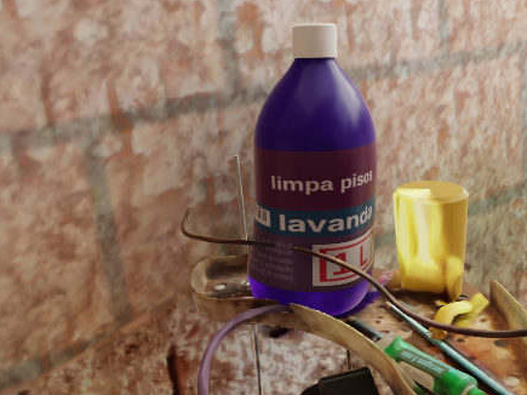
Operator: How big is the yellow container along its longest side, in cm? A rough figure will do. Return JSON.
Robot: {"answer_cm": 11}
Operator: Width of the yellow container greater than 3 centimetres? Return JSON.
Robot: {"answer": true}
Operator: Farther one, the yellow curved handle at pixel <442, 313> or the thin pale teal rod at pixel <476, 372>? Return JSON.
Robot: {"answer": "yellow curved handle"}
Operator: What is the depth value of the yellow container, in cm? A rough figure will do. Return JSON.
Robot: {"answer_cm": 46}
